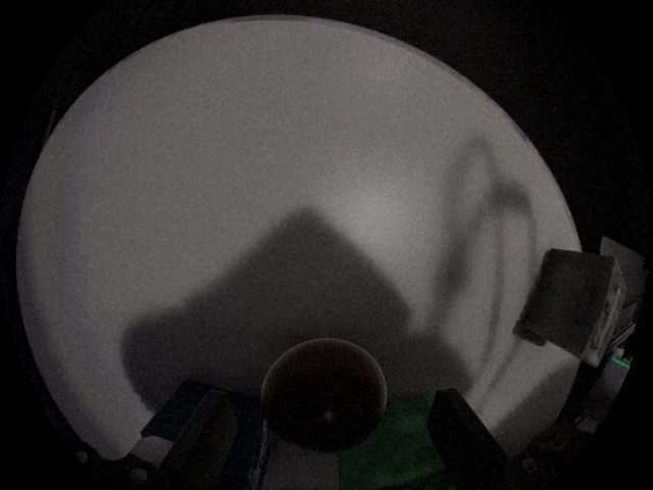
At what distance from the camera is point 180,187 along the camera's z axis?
0.095 meters

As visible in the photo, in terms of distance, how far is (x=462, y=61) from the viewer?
41.61 inches

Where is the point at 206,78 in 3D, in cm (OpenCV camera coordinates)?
(-6.7, -9.4, 9.0)

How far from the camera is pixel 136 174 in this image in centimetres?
9.4

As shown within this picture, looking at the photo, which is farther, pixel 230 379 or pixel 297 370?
pixel 230 379

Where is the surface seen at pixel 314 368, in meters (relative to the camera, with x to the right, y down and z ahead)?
(-0.004, 0.039, 0.064)

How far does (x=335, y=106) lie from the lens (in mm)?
92

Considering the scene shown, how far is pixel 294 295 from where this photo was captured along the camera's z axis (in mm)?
99

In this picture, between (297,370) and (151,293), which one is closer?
(297,370)

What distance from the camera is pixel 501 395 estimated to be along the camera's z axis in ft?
0.350

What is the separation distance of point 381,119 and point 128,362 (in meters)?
0.227

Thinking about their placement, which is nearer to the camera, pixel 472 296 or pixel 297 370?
pixel 297 370

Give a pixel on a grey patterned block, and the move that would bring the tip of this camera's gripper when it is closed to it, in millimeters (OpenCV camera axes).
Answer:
(567, 293), offset (135, -32, 2)

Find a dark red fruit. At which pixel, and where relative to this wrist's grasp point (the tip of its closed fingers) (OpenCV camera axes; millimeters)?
(317, 391), offset (-5, -16, -13)

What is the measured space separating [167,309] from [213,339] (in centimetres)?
3.2

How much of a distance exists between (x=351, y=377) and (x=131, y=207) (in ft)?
0.464

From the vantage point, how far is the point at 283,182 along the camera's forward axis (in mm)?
95

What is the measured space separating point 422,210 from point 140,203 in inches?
5.89

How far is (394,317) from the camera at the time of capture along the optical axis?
10.0 cm
